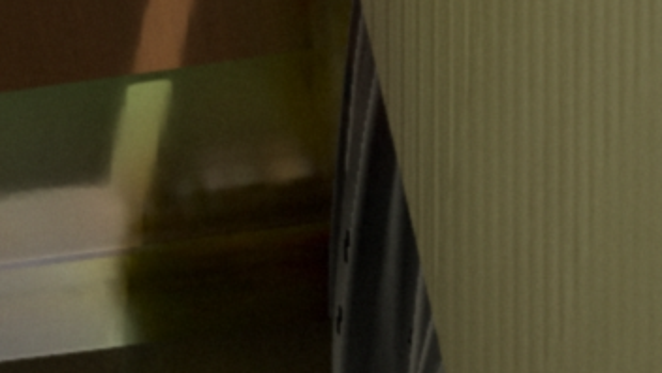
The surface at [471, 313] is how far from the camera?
~18.8 cm
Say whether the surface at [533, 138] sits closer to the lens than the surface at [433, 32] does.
yes
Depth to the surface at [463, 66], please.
~19.6 cm
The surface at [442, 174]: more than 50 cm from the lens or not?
no
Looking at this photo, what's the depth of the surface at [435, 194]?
~22.3 cm
